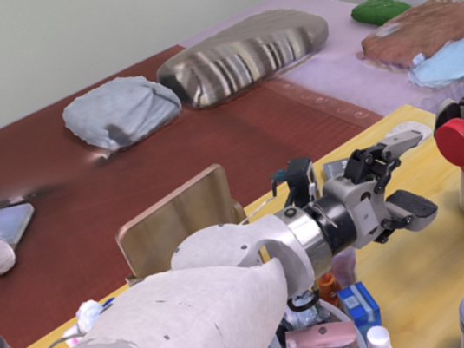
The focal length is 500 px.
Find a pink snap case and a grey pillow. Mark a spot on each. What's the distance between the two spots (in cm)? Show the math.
Pink snap case: pixel (317, 338), depth ≈ 58.6 cm
Grey pillow: pixel (114, 128), depth ≈ 166.8 cm
Offset across the image ≈ 72.4 cm
Depth offset = 166.8 - 58.6 = 108.2 cm
Total distance = sqrt(offset across the image^2 + depth offset^2) = sqrt(72.4^2 + 108.2^2) = 130.2 cm
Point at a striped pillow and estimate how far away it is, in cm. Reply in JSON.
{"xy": [269, 33], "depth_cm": 194.8}
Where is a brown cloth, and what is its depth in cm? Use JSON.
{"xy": [423, 22], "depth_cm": 176.4}
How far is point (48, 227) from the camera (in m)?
1.466
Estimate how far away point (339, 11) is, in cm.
228.7
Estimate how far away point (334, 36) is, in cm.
208.0
